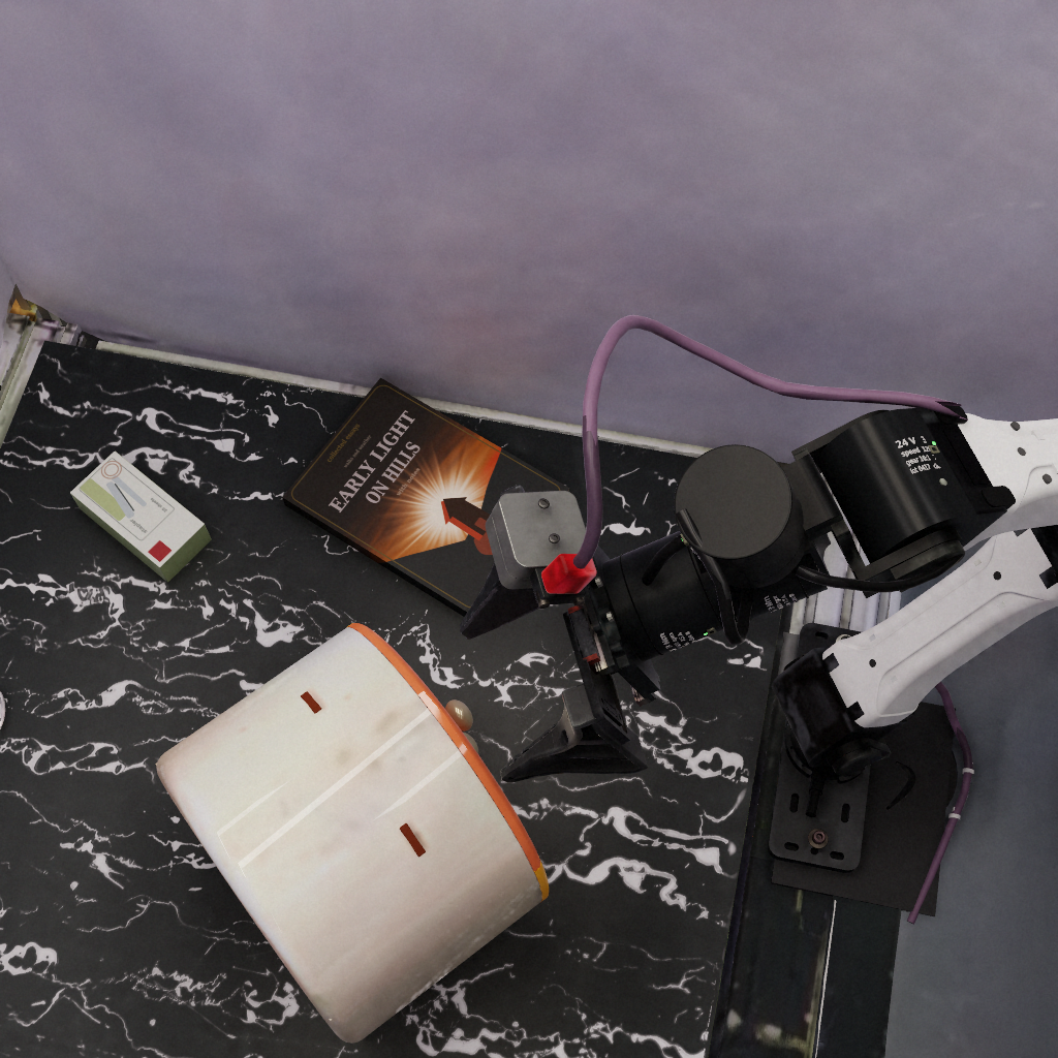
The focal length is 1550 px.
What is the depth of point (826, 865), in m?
1.206
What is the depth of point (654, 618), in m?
0.796
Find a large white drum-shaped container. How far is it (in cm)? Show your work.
Location: (366, 761)
Edge pixels: (268, 680), (462, 962)
Size in the image = √((462 - 268)² + (962 - 680)²) = 342 px
True size ≈ 22.9 cm
Depth = focal length · true size / size in the image = 1550 · 22.9 / 342 = 103.8 cm
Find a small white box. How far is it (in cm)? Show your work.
Location: (173, 532)
Edge pixels: (90, 473), (192, 558)
Size in the image = √((192 - 90)² + (558 - 473)²) = 133 px
True size ≈ 11.6 cm
Depth = focal length · true size / size in the image = 1550 · 11.6 / 133 = 135.2 cm
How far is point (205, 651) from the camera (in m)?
1.301
